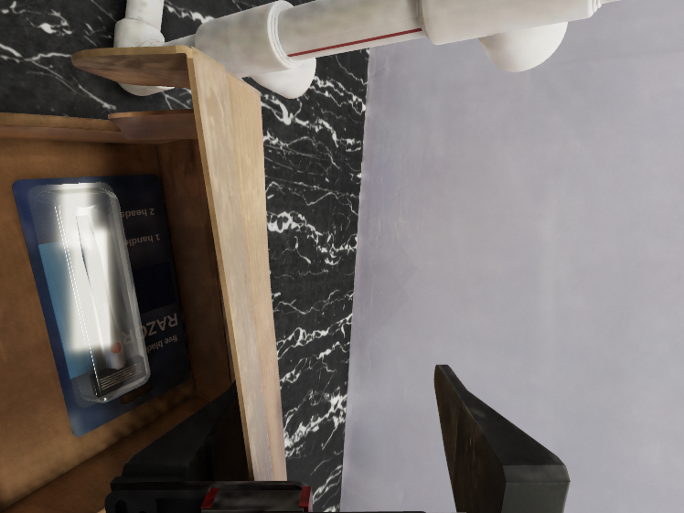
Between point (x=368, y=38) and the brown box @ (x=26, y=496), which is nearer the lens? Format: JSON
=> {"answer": "point (x=368, y=38)"}
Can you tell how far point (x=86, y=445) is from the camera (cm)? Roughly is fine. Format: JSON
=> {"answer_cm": 32}
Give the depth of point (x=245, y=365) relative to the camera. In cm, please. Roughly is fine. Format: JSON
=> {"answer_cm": 12}
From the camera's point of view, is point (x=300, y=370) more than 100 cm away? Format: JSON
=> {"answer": false}
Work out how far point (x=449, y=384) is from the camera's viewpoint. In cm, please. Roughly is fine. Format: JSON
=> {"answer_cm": 17}
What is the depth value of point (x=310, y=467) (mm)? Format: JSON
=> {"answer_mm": 589}
